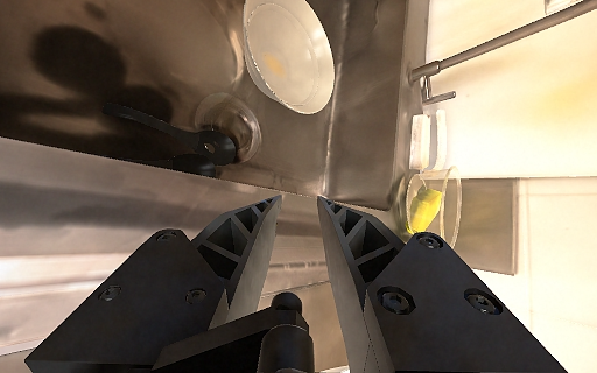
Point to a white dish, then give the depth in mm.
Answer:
(293, 19), 371 mm

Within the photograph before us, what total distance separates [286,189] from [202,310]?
393 mm

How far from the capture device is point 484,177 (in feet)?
1.417

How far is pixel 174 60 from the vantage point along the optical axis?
301 mm

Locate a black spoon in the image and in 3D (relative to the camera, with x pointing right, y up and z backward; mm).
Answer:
(201,138), at (-134, 66, -316)

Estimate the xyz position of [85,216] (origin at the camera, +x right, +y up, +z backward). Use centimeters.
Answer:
(-11.6, -1.6, -12.5)

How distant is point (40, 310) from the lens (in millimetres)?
106

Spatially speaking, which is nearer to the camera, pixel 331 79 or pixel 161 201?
pixel 161 201

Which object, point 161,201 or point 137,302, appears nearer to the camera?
point 137,302

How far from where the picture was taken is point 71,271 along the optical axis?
11.8cm

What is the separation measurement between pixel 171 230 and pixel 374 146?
0.439 metres

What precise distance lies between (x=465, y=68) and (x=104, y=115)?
61.9cm

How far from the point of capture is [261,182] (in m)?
0.392

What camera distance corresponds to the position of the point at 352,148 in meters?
0.484

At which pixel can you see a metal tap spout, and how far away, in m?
(549, 9), 0.252 m

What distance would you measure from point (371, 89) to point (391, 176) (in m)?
0.193

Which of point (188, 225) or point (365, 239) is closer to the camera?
point (365, 239)

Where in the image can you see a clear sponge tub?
[436,213]

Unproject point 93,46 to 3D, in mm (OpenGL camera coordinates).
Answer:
(-217, 149, -244)

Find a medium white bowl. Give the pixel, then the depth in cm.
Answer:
(272, 46), 37.8 cm

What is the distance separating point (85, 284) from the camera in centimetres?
11.7

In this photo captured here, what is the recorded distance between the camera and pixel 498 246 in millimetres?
418
